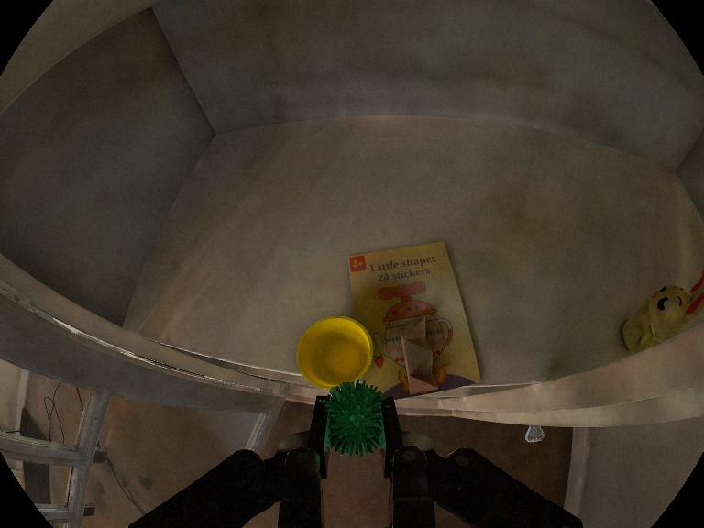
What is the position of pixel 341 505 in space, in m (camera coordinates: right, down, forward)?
(-0.034, 0.771, 0.638)

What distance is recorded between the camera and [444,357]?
22.1cm

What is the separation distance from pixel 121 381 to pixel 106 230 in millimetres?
196

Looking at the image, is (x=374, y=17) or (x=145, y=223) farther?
(x=145, y=223)

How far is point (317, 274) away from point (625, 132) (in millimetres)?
613

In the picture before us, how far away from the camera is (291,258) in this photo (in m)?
0.296

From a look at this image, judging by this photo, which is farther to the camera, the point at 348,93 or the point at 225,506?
the point at 348,93

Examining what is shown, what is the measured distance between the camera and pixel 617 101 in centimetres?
25.0

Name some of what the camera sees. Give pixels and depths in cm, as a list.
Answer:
- green spiky ball (346, 414): 10.8 cm
- yellow cup (337, 341): 24.1 cm
- small brown faceted ornament (421, 380): 19.7 cm

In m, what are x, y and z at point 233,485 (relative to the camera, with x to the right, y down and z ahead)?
(-0.038, 0.072, 0.063)

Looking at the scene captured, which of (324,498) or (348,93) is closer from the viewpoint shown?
(348,93)

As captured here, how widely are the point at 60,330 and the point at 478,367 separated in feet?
1.390

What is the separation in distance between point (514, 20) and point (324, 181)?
360 millimetres

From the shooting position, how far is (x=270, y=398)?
66.2 centimetres

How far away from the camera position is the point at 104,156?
0.234m

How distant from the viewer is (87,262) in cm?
22.8

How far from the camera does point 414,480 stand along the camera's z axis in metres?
0.068

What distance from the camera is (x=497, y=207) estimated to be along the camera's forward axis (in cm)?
29.4
